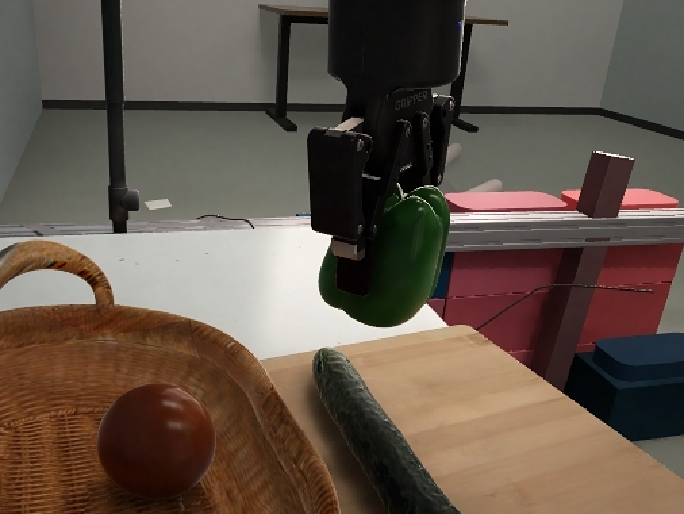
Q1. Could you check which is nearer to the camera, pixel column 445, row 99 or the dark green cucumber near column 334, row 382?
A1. Pixel column 445, row 99.

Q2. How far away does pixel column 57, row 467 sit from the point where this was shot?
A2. 431 mm.

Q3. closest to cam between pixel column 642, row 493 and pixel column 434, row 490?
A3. Pixel column 434, row 490.

